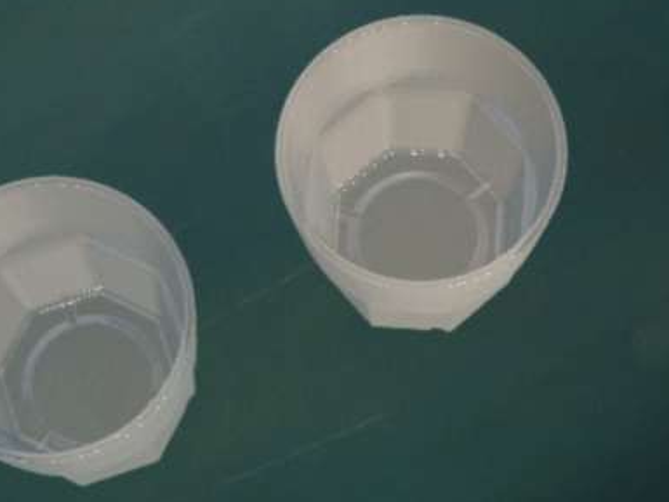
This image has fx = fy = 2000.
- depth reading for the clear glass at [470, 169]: 26 inches
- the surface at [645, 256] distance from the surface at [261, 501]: 6 inches
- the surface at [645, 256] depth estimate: 26 inches
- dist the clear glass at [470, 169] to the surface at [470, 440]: 4 inches
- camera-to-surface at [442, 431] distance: 25 inches
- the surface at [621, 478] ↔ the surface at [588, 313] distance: 2 inches
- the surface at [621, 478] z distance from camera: 25 inches
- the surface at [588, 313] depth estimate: 26 inches
